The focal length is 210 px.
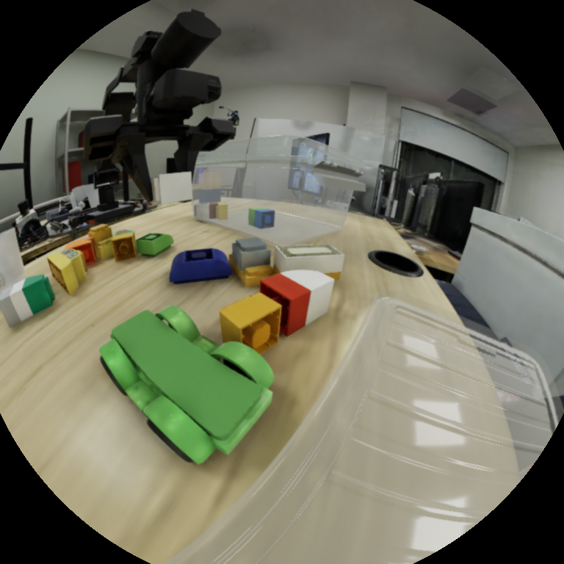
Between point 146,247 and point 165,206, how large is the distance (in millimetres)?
573

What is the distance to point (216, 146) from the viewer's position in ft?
0.83

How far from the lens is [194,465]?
6.5cm

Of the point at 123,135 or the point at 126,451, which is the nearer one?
the point at 126,451

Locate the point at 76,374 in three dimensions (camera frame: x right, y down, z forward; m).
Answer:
(-0.136, 0.061, 0.085)

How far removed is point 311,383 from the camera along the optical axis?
0.376 ft

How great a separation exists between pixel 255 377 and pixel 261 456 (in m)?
0.04

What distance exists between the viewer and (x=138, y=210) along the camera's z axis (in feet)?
1.92

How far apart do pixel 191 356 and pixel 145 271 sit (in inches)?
6.96

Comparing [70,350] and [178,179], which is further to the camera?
[178,179]

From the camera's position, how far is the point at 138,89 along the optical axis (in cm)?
13.9

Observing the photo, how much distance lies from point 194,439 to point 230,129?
30.1 cm

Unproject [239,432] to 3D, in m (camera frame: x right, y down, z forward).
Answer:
(-0.016, 0.057, 0.066)

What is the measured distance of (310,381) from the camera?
0.12 m

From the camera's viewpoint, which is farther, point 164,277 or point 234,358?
point 164,277

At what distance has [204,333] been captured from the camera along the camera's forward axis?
0.471ft

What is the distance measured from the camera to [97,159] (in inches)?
5.83

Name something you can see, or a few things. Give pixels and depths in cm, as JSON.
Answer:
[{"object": "green toy car", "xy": [206, 400], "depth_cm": 7.2}, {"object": "long yellow block", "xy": [65, 272], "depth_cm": 14.3}]
